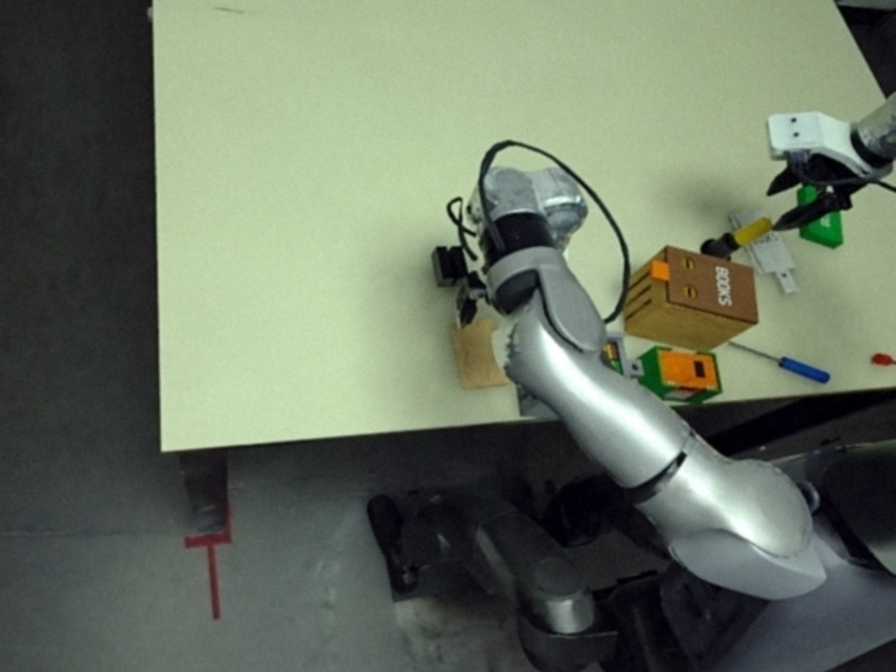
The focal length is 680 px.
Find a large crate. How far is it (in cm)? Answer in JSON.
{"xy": [708, 314], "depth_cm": 77.2}
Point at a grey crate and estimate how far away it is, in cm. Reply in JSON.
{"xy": [635, 371], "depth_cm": 73.7}
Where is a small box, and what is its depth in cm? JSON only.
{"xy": [652, 379], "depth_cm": 78.9}
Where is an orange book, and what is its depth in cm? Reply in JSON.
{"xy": [692, 375], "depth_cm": 78.7}
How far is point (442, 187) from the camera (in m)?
0.869
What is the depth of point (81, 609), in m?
1.256
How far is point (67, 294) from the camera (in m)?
1.488
